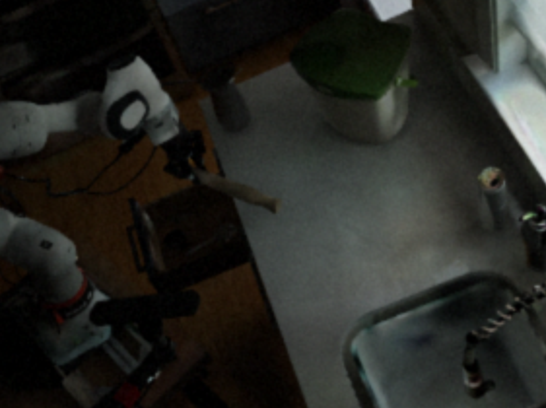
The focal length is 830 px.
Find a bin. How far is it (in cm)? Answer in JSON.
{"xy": [360, 59], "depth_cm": 187.0}
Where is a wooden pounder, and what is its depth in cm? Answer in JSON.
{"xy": [257, 197], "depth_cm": 194.0}
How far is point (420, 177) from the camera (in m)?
1.93
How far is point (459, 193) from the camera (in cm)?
187.8
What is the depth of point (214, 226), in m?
2.44
